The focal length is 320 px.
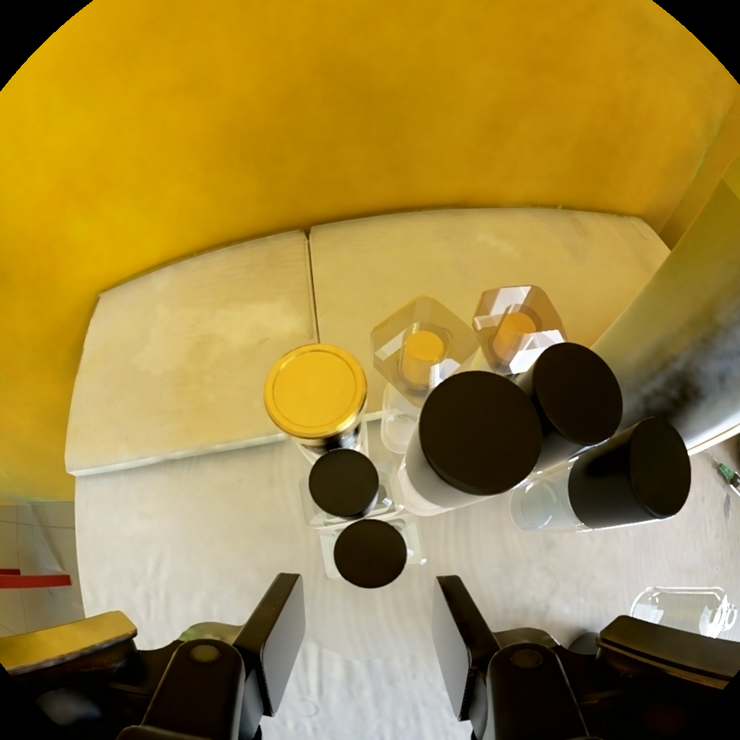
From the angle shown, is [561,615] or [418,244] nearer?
[561,615]

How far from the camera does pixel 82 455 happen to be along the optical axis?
0.147m

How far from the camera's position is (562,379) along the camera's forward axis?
78mm

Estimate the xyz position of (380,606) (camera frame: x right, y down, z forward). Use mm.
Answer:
(5, 113, 126)

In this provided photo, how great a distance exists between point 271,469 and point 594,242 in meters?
0.325

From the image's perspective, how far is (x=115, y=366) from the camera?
17.8 centimetres

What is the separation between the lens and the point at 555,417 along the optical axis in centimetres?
7.3

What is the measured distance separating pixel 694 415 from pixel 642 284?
0.228 metres

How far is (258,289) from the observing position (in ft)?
0.669

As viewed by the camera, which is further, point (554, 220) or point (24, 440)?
point (24, 440)

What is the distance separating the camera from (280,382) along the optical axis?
3.38 inches

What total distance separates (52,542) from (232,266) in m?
1.566

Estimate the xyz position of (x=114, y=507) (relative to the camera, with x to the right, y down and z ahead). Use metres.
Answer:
(-0.158, 0.084, 0.143)

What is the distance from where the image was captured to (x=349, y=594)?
5.08 inches

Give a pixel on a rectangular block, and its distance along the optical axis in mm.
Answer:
[234, 312], 195 mm

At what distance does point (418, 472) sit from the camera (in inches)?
3.26

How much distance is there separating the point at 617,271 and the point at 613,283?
0.074ft

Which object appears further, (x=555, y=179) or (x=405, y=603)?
(x=555, y=179)
